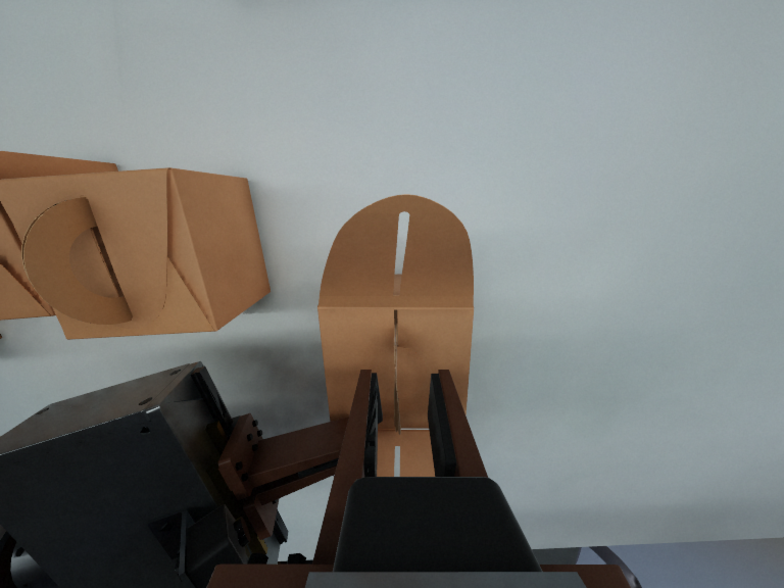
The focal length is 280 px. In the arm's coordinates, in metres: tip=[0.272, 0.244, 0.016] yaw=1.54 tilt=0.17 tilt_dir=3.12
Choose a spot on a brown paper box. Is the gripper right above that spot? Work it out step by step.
Brown paper box: at (81, 247)
Where the gripper would land: (400, 329)
Offset right in the image ~ -0.176 m
Offset up in the image ~ 0.053 m
Image right, in the arm's axes = (cos(yaw), sin(yaw)) = (cos(1.54), sin(1.54)) = (0.031, 1.000)
Image up, in the arm's axes = (-sin(yaw), cos(yaw)) = (-1.000, 0.031)
Move = offset right * image right + offset up * image up = -0.176 * (0.031, 1.000) + 0.053 * (-1.000, 0.031) = (-0.058, -0.174) m
New position = tip + move = (0.272, 0.244) + (-0.058, -0.174) = (0.214, 0.070) m
Distance to move = sqrt((-0.058)**2 + (-0.174)**2) = 0.183 m
Lined up (within 0.02 m)? 0.183 >= 0.02, so no
